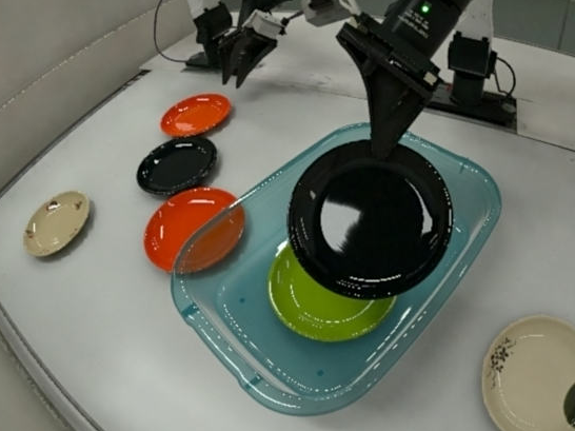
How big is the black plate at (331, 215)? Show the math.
Real size ~ 15.0 cm
Edges: (286, 219), (453, 219)
Apparent size = 453 - 286 = 167 px
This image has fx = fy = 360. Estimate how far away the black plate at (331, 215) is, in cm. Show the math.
Depth = focal length * real size / apparent size = 360 * 15.0 / 167 = 32.3 cm
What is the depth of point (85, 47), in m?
0.796
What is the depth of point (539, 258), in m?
0.393
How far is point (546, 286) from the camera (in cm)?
36.5
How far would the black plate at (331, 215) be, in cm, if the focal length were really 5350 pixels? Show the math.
Depth = focal length * real size / apparent size = 5350 * 15.0 / 167 = 480.5 cm
